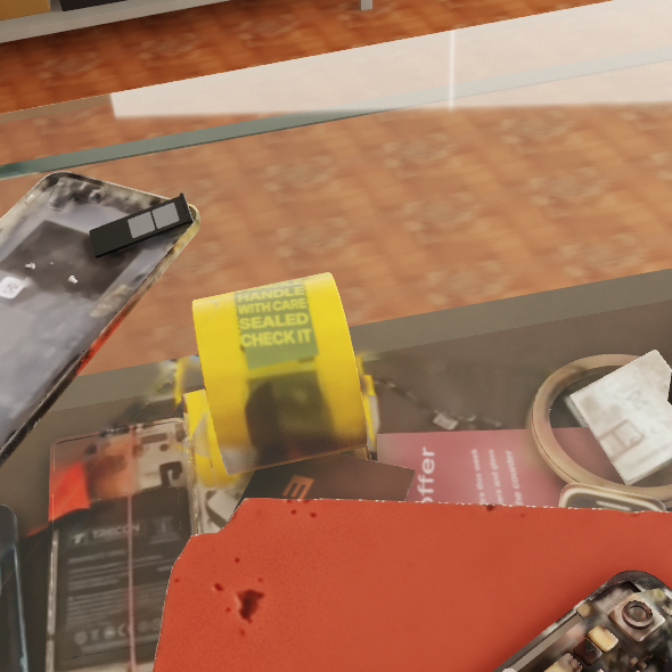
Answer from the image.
the black rectangular bar @ (174, 214) → pixel (547, 599) length ... 8 inches
lens-to-black rectangular bar @ (174, 214) distance ... 15 inches
pixel (85, 231) compared to pixel (175, 591), nearer ... pixel (175, 591)
